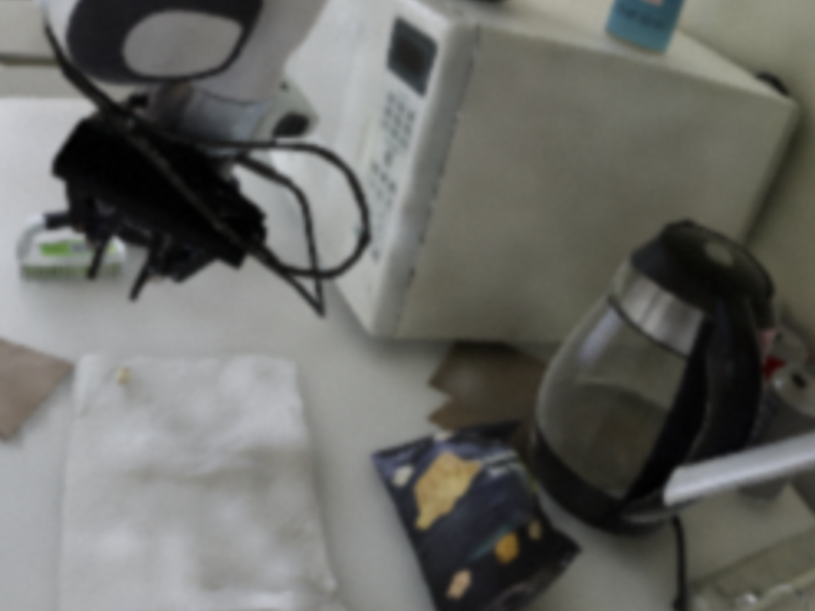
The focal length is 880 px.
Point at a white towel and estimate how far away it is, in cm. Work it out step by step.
Pixel: (185, 445)
Opposite edges: (66, 491), (311, 483)
Size in pixels = √((311 − 66)² + (491 − 483)²) = 245 px
True size ≈ 17.6 cm
Distance = focal length × true size / size in pixels = 880 × 17.6 / 245 = 63.2 cm
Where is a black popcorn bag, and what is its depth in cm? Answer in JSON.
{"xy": [507, 533], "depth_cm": 56.0}
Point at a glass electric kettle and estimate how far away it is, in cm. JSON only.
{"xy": [714, 336], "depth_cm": 54.9}
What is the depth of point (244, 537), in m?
0.597
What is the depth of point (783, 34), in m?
0.752
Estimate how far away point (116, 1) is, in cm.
39.9
